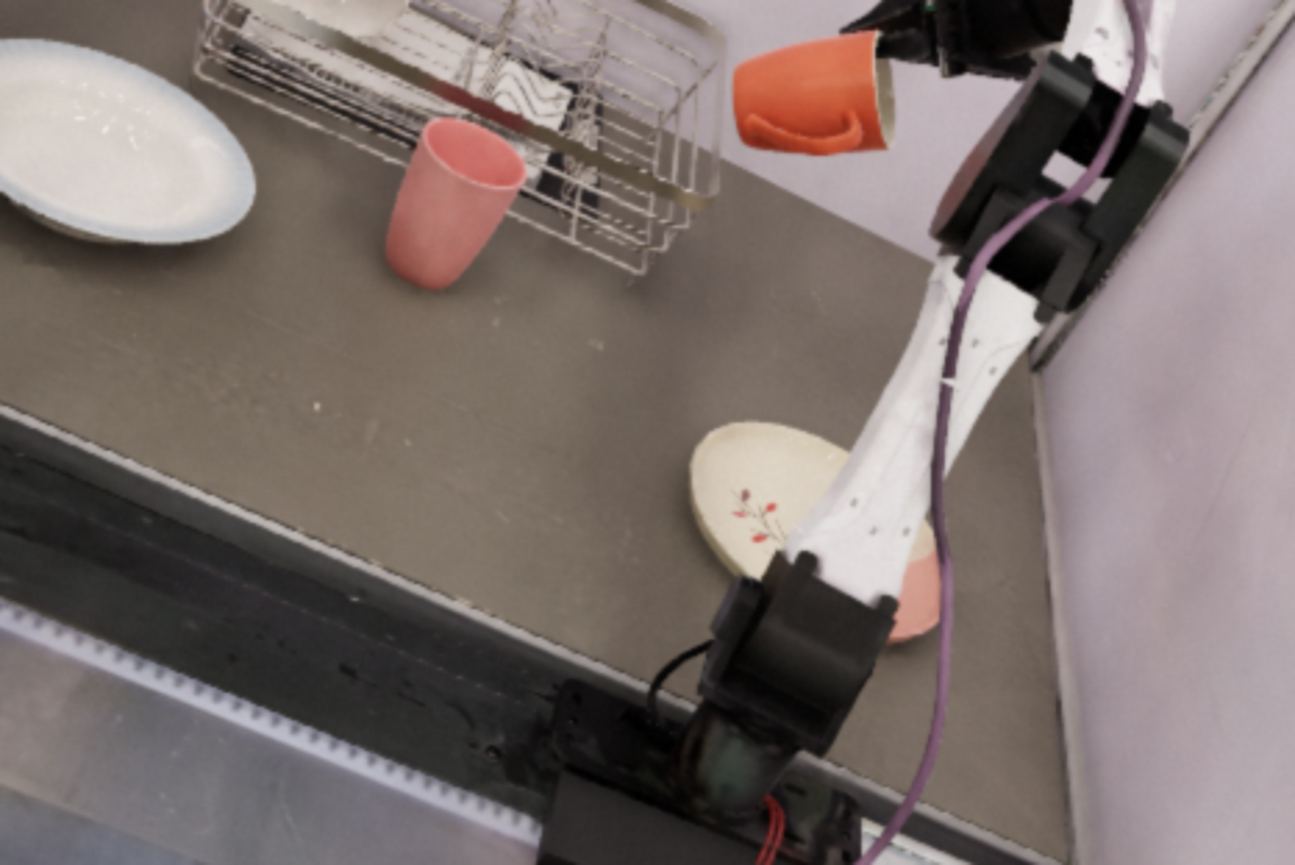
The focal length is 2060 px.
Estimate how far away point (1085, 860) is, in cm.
140.7
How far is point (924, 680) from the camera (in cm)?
141.4
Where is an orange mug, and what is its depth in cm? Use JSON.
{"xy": [810, 82], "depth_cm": 141.2}
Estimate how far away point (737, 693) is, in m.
1.150
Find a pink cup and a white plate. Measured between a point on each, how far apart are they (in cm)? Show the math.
Pink cup: at (459, 184), depth ≈ 140.9 cm
White plate: at (168, 154), depth ≈ 141.3 cm
Difference in the image plane ≈ 20.2 cm
Depth difference = 141.3 - 140.9 = 0.4 cm
Distance = √(difference in the image plane² + depth difference²) = √(20.2² + 0.4²) = 20.2 cm
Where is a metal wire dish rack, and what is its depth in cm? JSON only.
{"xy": [426, 82], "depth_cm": 147.6}
